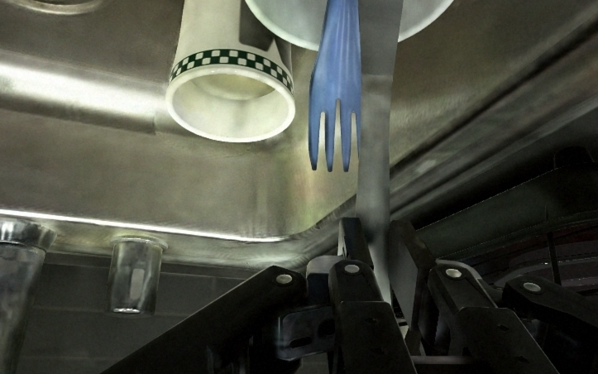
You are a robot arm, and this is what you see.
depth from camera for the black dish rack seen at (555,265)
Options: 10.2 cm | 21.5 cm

21.5 cm

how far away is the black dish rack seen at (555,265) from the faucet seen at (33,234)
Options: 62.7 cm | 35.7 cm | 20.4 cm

35.7 cm

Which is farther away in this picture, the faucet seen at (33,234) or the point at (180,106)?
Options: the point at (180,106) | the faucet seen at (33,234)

the faucet seen at (33,234)

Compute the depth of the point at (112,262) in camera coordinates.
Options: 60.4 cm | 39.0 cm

39.0 cm

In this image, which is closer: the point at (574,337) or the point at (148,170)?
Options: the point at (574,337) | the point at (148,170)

the point at (574,337)

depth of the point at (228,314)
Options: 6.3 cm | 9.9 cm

9.9 cm

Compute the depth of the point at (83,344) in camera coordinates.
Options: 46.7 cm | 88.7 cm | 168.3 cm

46.7 cm

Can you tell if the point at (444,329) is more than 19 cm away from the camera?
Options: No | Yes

No

